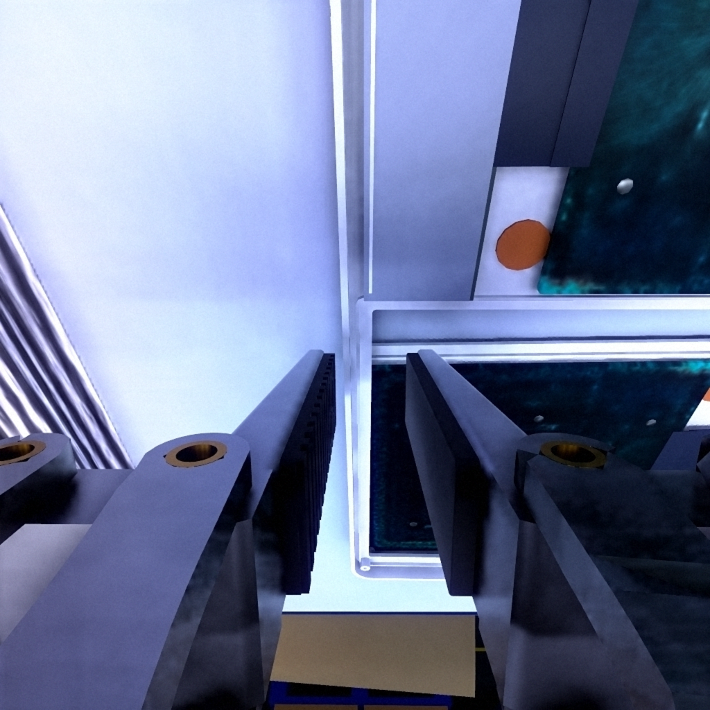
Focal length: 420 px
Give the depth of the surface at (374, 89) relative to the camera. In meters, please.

About 0.083 m

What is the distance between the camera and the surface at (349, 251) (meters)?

About 0.107 m

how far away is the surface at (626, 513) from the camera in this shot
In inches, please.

About 1.3 in

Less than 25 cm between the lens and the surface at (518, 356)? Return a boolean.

True

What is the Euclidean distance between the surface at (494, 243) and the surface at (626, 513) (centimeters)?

About 8.4 cm

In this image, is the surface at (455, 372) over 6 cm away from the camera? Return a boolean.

True

